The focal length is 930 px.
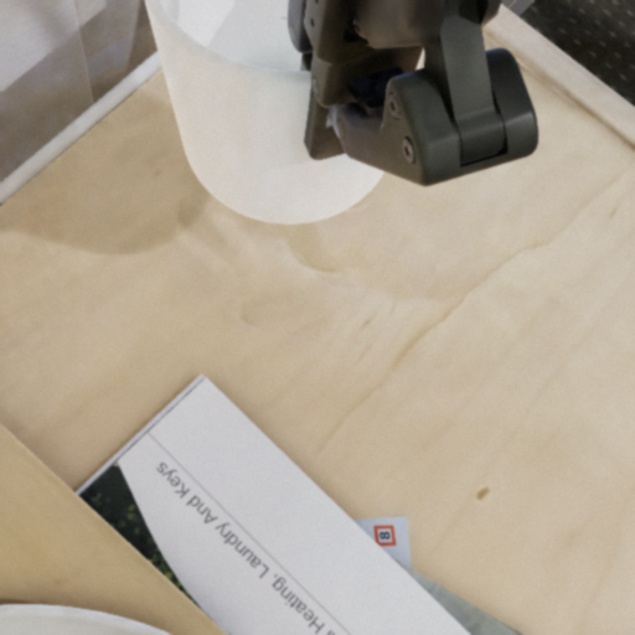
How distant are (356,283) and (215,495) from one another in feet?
0.382

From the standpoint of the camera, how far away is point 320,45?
0.720 ft

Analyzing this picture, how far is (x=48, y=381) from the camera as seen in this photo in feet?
1.296

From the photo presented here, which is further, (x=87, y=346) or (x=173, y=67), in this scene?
(x=87, y=346)

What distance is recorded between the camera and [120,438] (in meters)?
0.391

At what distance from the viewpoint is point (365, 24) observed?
0.204m

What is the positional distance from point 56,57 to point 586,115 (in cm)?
35.4

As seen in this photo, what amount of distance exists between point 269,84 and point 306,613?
213 mm

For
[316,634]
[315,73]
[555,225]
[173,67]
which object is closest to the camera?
[315,73]

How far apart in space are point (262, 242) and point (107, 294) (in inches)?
2.91

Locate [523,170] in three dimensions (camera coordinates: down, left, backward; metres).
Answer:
(-0.072, -0.102, -0.459)

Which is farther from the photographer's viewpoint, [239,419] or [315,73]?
[239,419]

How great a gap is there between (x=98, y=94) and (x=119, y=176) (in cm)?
30.7

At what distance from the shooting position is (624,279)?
1.461 feet

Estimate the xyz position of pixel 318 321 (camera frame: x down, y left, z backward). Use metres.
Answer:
(0.002, 0.000, -0.419)

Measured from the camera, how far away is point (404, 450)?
15.89 inches

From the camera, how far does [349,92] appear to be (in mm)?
240

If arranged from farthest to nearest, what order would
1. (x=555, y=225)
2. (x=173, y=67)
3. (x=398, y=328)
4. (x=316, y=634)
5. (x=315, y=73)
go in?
(x=555, y=225)
(x=398, y=328)
(x=316, y=634)
(x=173, y=67)
(x=315, y=73)

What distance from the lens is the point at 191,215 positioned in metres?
0.430

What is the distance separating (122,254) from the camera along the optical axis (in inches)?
16.49

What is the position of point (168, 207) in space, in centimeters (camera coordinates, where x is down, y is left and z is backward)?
(-5.1, 6.9, -42.9)

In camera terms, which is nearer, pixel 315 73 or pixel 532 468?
pixel 315 73

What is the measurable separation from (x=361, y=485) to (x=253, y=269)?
0.356 ft
